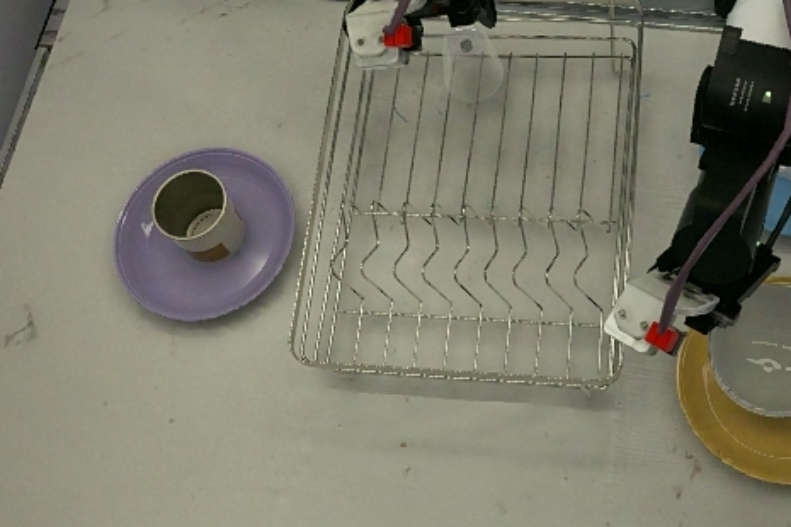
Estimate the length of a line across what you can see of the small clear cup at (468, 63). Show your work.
Physical size ≈ 5.7 cm
Endpoints: (444, 68), (498, 57)
Apparent size = √((498 − 444)² + (68 − 57)²) = 55 px
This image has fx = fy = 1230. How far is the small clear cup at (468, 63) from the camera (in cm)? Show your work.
Distance = focal length × physical size / apparent size = 1230 × 5.7 / 55 = 127.5 cm
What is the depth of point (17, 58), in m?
1.435
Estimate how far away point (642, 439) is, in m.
1.141
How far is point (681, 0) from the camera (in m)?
1.316
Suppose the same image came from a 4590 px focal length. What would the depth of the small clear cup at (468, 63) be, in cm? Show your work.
Distance = focal length × physical size / apparent size = 4590 × 5.7 / 55 = 475.7 cm
